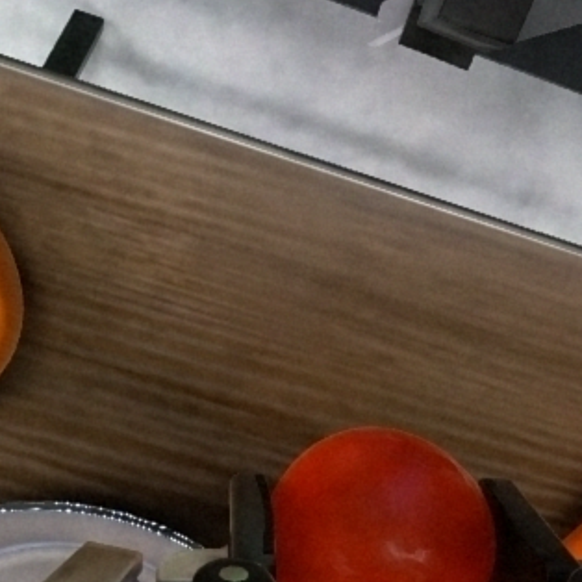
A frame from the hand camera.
Query: Find the distance between the spot at pixel column 451, row 286 and the spot at pixel column 456, row 254. I need it in metres.
Result: 0.007 metres
Query: From the viewpoint of this shot, is the spot at pixel column 193, row 506 under 0.28 metres away? Answer yes or no.
Result: yes
Query: Which is the more distant of the spot at pixel column 484, row 43 and the spot at pixel column 21, row 253?
Result: the spot at pixel column 484, row 43
Query: how far is the spot at pixel column 379, row 251 from the spot at pixel column 193, row 506 in real life
I need it in metres.
Result: 0.078 metres
